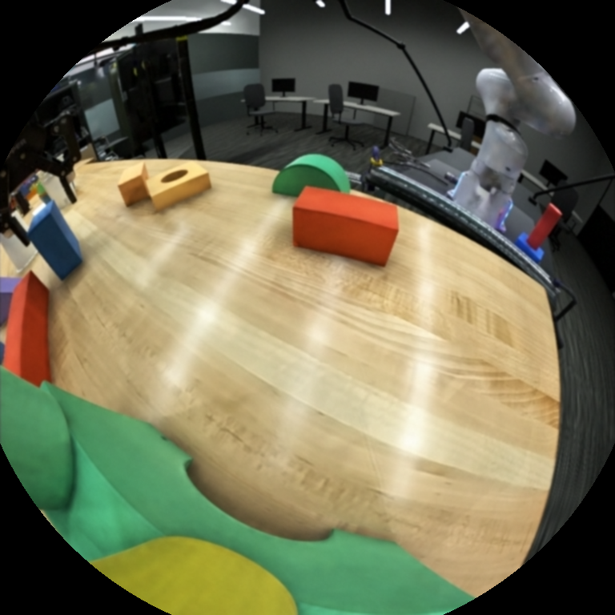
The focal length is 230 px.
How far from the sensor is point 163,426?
101mm

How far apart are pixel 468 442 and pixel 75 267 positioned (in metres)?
0.392

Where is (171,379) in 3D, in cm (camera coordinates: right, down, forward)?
(-8.1, 4.3, 11.8)

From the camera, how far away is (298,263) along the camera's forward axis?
17.3cm

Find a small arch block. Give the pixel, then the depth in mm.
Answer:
[130, 180], 211 mm

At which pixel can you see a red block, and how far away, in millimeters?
(325, 215), 151 millimeters

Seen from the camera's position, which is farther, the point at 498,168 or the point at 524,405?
the point at 498,168

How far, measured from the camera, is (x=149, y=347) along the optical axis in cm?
12.8

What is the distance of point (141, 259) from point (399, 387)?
233 millimetres

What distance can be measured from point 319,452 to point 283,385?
0.041m

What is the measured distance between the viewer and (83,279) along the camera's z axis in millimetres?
161

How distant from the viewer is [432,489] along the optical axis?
0.282 feet

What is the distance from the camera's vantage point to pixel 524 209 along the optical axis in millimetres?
599

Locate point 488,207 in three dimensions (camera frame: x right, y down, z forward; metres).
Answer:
(0.410, -0.226, 0.379)

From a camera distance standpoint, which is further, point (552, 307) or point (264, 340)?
point (552, 307)

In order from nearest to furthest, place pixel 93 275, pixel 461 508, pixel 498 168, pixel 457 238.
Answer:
pixel 461 508
pixel 93 275
pixel 457 238
pixel 498 168

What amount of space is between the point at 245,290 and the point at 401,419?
0.424ft

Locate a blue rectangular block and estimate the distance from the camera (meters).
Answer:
(63,247), 0.144 meters

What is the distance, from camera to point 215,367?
0.125 metres

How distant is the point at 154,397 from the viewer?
0.362ft

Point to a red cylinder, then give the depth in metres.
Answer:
[542, 228], 0.301 metres
